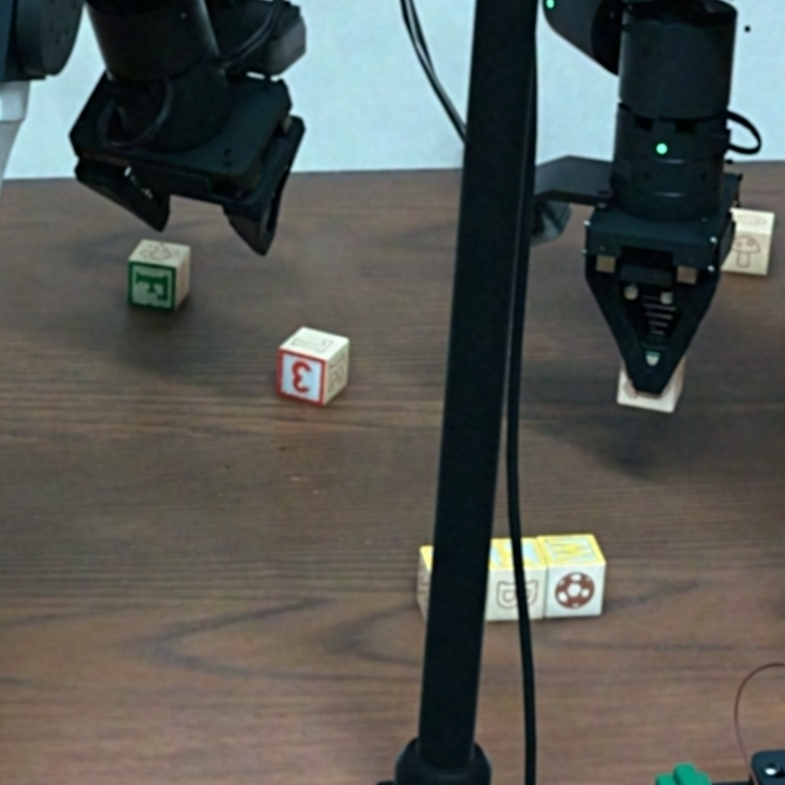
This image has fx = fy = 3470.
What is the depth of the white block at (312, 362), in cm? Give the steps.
Physical span ~ 4.1 cm
Endpoints: (303, 400), (321, 332)
Span in the image = sqrt((321 - 303)**2 + (400 - 332)**2) = 70 px
Depth = focal length * physical span / span in the image = 3470 * 4.1 / 70 = 203.2 cm
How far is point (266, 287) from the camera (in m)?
2.074
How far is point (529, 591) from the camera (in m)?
1.732
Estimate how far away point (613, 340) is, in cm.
203.3
